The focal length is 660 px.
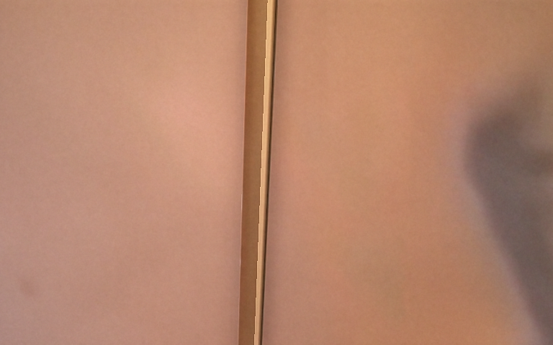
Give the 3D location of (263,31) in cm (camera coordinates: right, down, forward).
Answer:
(-0.2, -2.5, 11.6)

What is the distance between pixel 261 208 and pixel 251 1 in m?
0.04

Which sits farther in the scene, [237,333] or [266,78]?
[237,333]

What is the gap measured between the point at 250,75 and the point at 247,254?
0.04m

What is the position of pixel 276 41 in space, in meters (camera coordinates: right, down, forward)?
(0.000, -0.024, 0.119)

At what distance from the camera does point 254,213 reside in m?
0.13

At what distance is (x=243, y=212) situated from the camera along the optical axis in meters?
0.13

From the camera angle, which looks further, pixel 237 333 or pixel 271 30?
pixel 237 333

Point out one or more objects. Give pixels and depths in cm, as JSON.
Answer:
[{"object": "wooden chopstick", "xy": [263, 25], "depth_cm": 11.6}]

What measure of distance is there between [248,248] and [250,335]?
0.79 inches

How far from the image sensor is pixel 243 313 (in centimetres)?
13.6

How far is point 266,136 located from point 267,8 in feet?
0.08

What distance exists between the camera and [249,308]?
0.14 m

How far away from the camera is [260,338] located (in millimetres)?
138

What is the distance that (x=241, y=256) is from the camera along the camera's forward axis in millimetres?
133

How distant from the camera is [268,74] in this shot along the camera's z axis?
12.0 centimetres

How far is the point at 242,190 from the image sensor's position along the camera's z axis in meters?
0.13
